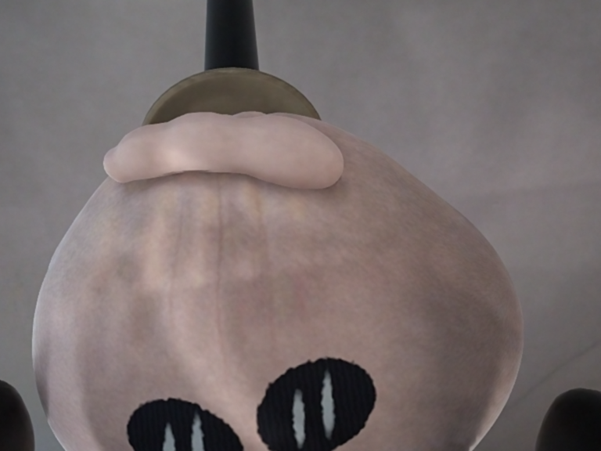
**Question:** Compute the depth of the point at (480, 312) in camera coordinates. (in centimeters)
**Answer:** 11.0

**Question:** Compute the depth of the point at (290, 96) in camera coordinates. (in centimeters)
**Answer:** 15.0

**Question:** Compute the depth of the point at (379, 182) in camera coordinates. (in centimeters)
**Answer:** 10.8

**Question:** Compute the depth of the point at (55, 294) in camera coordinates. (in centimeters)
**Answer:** 11.1

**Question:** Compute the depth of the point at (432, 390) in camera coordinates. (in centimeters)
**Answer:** 10.3

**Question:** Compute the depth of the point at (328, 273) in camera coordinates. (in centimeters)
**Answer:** 9.8

